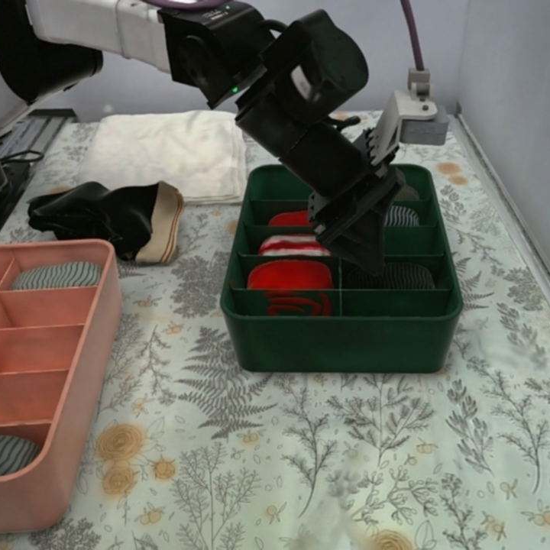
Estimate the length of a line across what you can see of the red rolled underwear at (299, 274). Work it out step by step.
True span: about 9.0 cm
Opposite edges: (249, 274), (330, 274)
Apparent span = 330 - 249 = 81 px
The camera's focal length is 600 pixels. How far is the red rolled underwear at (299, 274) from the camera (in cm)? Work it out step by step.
Distance = focal length * true span / apparent span = 600 * 9.0 / 81 = 66.7 cm
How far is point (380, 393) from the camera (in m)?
0.61
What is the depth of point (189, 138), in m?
1.03
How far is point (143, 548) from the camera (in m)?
0.49
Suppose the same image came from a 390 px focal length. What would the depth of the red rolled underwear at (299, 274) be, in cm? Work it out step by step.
Distance = focal length * true span / apparent span = 390 * 9.0 / 81 = 43.3 cm
